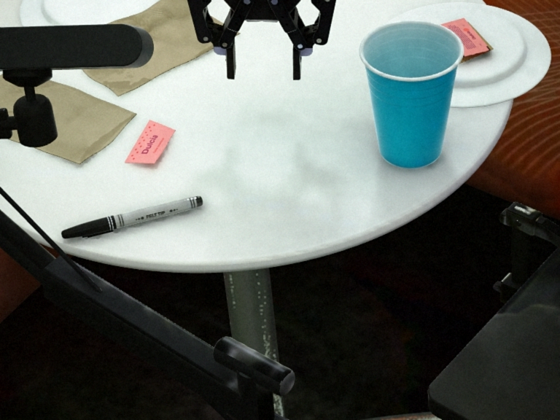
Looking through the camera, the pink packet at (x=152, y=137) is about 1.56 meters away.
Between the surface at (x=310, y=56) and the surface at (x=288, y=240), the one that lies farther from the camera is the surface at (x=310, y=56).
The straight-line distance between the surface at (x=429, y=406) and the blue cup at (x=405, y=129) is 0.29 meters.
